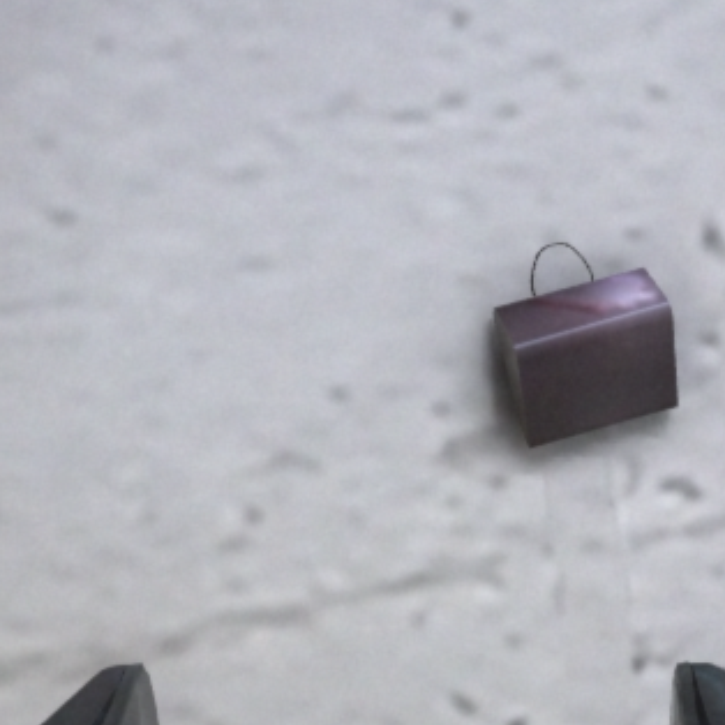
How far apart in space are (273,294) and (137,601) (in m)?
0.040

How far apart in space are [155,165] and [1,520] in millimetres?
46

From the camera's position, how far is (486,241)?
16.0 centimetres

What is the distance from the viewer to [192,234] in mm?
158

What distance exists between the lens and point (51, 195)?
0.514ft

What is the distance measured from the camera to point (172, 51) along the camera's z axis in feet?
0.510

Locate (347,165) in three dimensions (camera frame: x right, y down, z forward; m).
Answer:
(-0.002, -0.024, 0.158)

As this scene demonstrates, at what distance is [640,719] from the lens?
0.549 ft

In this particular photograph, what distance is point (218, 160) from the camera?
0.157 meters

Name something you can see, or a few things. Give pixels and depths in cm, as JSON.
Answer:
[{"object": "small dark block", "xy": [601, 368], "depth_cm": 15.3}]

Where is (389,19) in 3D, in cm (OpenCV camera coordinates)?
(0.3, -4.2, 15.6)

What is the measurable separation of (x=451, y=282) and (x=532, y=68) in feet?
0.093

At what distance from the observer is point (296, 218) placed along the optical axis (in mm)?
158

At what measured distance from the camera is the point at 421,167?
15.9 cm
